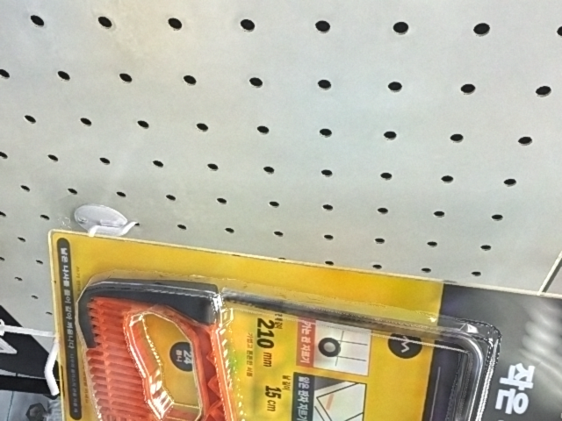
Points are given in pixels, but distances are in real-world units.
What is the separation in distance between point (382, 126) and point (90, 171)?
0.158 metres

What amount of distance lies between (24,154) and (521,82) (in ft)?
0.807

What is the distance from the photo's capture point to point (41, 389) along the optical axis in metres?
0.698

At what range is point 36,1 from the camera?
0.773 ft

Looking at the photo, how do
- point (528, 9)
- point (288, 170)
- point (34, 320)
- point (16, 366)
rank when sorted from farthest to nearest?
point (16, 366) > point (34, 320) > point (288, 170) > point (528, 9)

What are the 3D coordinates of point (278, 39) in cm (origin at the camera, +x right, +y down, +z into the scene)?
(-0.1, -6.7, 23.4)

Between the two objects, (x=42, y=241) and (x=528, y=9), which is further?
(x=42, y=241)

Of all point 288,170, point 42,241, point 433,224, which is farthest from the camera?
point 42,241

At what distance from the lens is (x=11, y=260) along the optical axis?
42.3cm

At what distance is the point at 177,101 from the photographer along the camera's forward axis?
0.886 feet

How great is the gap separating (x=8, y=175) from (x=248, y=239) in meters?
0.140

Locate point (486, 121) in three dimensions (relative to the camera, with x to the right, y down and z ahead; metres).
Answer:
(0.087, -0.038, 0.255)

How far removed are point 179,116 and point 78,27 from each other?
58mm

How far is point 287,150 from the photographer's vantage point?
287 millimetres

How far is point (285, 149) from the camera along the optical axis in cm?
28.7

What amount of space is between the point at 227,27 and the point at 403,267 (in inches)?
7.49

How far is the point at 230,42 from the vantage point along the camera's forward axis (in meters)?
0.239

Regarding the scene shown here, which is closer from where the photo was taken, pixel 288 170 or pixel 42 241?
pixel 288 170

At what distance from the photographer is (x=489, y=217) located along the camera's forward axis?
0.309 m

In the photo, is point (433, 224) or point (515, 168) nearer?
point (515, 168)

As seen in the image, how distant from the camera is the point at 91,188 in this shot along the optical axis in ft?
1.102

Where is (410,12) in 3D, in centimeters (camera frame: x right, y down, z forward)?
(4.7, -7.1, 21.7)
